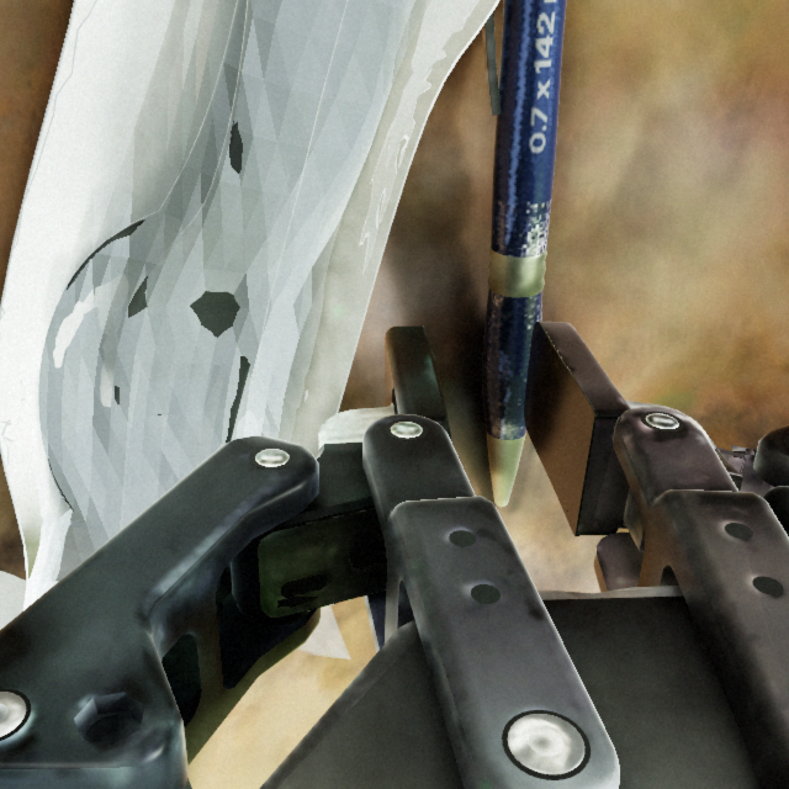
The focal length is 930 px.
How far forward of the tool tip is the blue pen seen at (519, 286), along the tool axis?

0.8 cm

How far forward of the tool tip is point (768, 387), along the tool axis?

2.1 cm

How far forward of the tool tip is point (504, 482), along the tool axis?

1.1 cm

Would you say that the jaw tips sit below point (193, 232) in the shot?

yes

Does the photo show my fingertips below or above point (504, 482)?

above

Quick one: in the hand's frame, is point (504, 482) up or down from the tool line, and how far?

3.2 cm down

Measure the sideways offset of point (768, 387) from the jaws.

6.9 cm right

